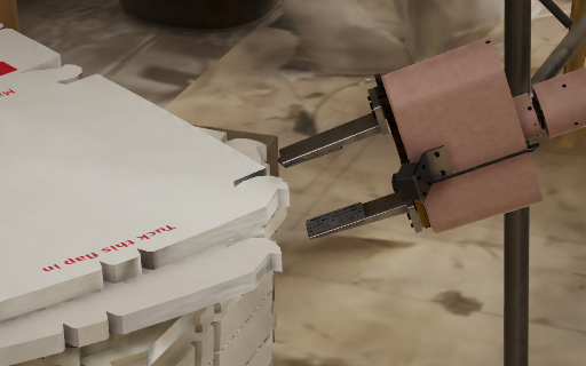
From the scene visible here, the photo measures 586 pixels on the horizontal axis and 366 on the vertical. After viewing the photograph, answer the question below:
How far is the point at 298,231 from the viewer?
250.1cm

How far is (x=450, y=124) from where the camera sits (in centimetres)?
156.0

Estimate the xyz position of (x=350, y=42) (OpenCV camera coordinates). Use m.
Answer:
(0.092, -0.223, 3.058)

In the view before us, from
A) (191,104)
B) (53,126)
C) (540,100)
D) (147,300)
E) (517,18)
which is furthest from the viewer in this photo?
(191,104)

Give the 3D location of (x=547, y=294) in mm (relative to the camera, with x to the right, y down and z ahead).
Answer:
(310, 136, 2344)

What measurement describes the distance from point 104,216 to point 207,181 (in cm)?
10.0

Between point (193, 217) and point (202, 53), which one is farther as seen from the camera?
point (202, 53)

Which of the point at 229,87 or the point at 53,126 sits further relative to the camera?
the point at 229,87

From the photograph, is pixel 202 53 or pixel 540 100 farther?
pixel 202 53

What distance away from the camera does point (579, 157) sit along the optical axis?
2676mm

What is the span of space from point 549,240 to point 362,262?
24.7cm

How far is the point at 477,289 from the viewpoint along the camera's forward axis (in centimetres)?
235.7

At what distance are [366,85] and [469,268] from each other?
576 mm

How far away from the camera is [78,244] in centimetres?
149.3

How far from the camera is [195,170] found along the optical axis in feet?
5.274

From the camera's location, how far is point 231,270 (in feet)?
4.869

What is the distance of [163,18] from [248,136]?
0.645 m

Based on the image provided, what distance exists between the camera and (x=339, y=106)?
2.843 m

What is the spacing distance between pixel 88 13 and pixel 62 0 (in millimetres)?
78

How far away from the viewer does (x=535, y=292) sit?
7.707ft

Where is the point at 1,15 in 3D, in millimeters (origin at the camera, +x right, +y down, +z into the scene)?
(-456, -262, 3009)

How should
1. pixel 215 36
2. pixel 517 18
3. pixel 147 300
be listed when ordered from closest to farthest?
1. pixel 147 300
2. pixel 517 18
3. pixel 215 36

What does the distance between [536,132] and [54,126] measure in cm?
42.6
